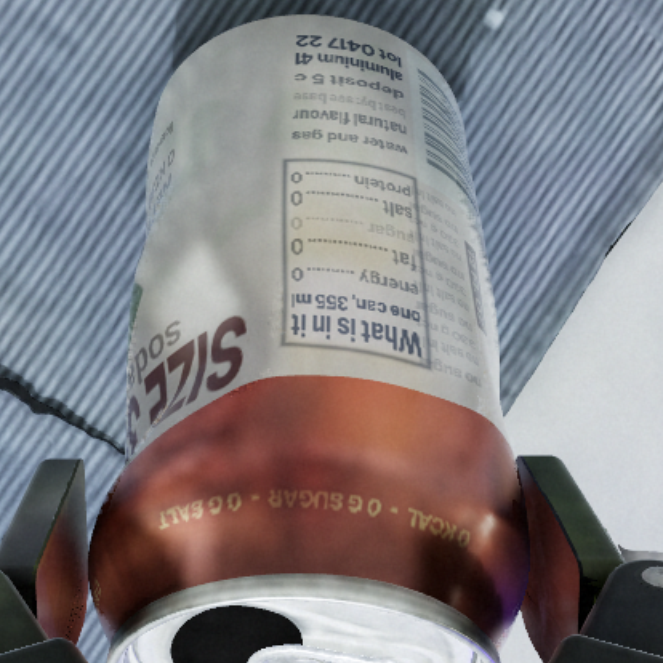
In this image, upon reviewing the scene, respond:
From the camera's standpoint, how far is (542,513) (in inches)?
6.55

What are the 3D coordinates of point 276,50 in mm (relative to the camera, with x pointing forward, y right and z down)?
(206, -10, -53)

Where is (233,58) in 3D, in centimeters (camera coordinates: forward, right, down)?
(20.9, -1.9, -5.2)

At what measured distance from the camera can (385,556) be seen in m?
0.150

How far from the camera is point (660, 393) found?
0.299 m

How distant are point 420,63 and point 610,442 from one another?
12.7 centimetres

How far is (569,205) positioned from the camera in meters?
0.276

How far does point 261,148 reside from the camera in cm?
19.1

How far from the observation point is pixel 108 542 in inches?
6.31

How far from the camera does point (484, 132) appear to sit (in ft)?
0.873

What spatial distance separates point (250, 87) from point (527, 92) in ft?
0.292

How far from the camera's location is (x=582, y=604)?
0.485 feet

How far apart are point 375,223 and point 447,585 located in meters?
0.057

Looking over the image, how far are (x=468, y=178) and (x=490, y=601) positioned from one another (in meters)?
0.079

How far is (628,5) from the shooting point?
26.3 centimetres

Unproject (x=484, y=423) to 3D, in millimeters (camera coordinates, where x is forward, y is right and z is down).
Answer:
(167, 22, 13)
